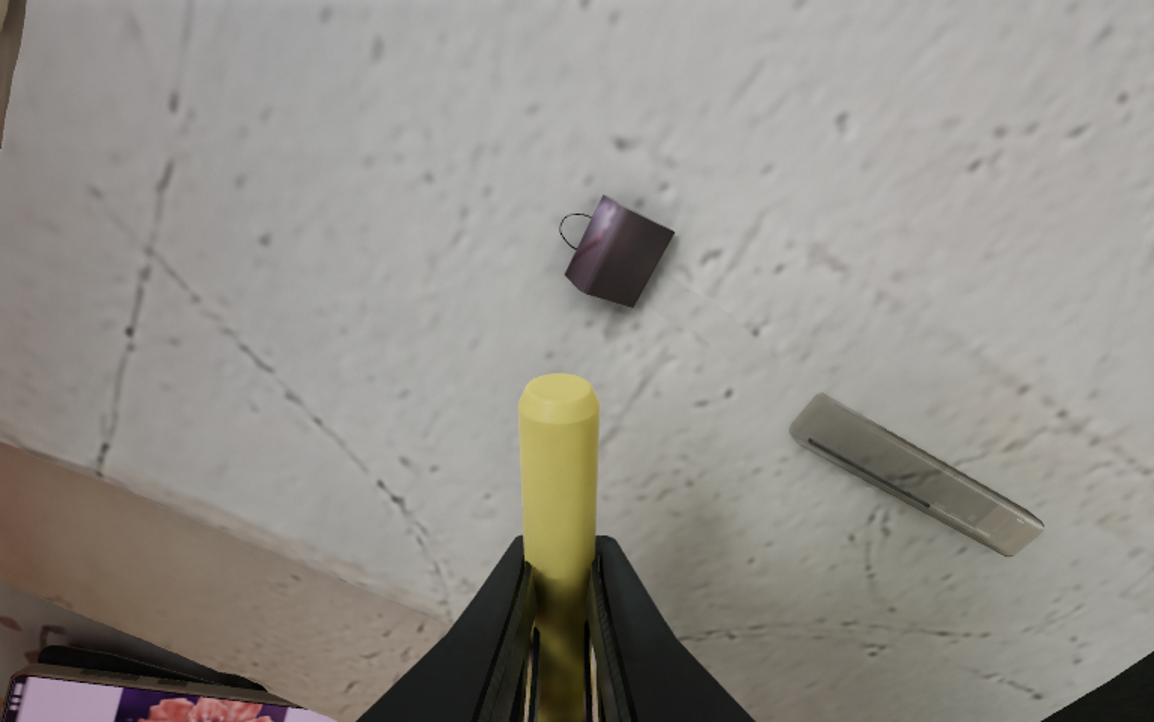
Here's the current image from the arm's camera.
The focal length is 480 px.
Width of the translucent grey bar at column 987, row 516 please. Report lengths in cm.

Roughly 1.4 cm

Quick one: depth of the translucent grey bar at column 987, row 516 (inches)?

Roughly 5.0 in

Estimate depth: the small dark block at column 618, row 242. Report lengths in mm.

Roughly 99 mm

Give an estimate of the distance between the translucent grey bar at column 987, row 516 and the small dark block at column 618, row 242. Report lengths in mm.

Roughly 122 mm

